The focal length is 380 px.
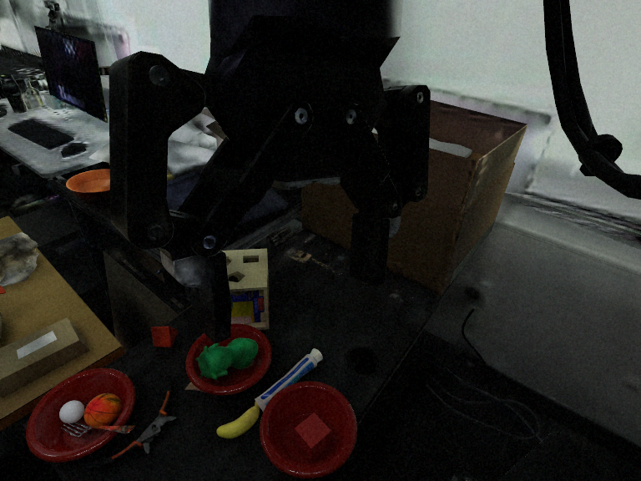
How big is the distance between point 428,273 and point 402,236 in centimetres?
12.2

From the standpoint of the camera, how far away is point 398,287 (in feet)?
3.491

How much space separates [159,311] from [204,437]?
0.502 metres

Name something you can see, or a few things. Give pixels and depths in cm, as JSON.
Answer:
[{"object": "green toy", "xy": [230, 354], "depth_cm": 77.8}, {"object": "red bowl", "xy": [342, 427], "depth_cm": 70.7}, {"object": "orange ball", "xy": [107, 402], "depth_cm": 69.9}, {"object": "utensil", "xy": [128, 428], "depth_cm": 64.0}, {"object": "tan box", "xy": [21, 367], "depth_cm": 74.0}]

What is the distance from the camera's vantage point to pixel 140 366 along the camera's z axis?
830 millimetres

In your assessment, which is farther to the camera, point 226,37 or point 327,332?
point 327,332

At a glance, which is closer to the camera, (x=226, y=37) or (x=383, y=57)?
(x=226, y=37)

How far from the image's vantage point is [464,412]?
154.1 cm

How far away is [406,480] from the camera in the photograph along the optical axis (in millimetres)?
1330

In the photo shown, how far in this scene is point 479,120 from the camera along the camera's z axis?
1.182 meters

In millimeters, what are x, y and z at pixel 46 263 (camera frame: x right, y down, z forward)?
(-757, 63, 1048)

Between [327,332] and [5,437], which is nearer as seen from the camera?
[327,332]

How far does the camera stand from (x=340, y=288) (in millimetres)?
1053

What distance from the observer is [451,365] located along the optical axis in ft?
5.656

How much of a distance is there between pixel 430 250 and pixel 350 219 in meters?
0.254

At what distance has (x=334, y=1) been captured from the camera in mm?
118

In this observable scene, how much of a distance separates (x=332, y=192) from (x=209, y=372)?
600 millimetres

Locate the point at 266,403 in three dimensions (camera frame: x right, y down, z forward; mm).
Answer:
(-106, 321, 746)
